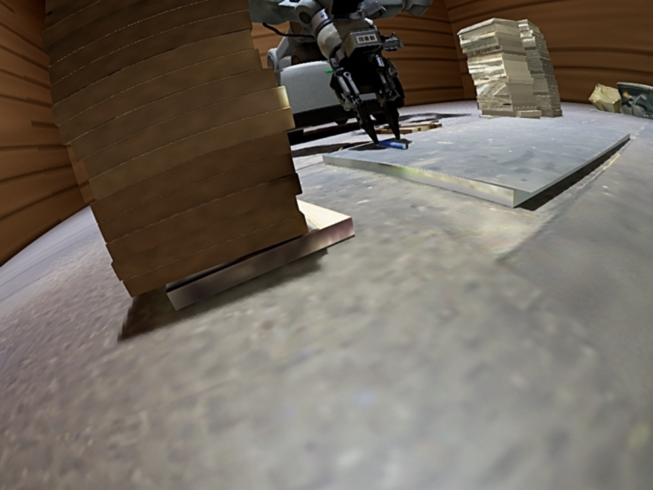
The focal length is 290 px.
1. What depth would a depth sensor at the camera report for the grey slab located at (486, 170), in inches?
7.9 in
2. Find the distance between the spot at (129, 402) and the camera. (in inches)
3.2 in
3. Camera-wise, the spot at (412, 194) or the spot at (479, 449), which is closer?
The spot at (479, 449)
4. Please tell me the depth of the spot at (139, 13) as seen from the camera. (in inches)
3.4 in
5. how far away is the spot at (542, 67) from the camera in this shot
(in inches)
22.9 in
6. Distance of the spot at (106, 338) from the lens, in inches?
4.9 in
